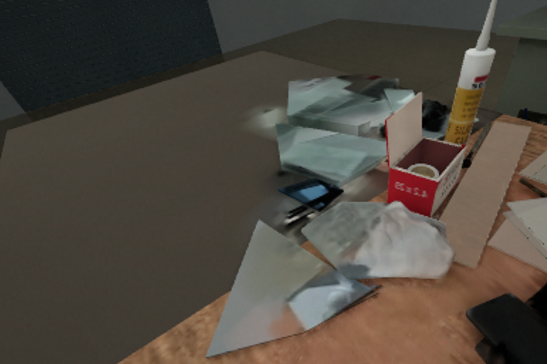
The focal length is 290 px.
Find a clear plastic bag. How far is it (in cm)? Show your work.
Location: (350, 239)
Opposite edges: (309, 241), (447, 239)
Span in pixels = √((447 − 309)² + (241 − 239)²) = 138 px
True span ≈ 22.5 cm
Distance = focal length × true span ÷ span in pixels = 290 × 22.5 ÷ 138 = 47.3 cm
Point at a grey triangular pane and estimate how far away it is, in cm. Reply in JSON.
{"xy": [266, 302], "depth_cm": 44.2}
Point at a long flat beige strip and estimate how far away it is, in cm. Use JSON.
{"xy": [473, 212], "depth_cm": 52.3}
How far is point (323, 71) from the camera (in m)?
1.216
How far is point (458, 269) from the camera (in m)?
0.447
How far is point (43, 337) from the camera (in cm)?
45.0
